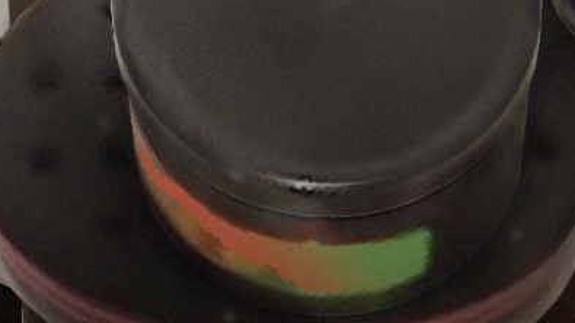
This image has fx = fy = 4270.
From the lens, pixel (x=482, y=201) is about 89 centimetres away.
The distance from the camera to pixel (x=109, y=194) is 92 centimetres.
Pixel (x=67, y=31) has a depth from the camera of 94 centimetres.
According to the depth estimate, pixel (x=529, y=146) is 93 centimetres from the camera.
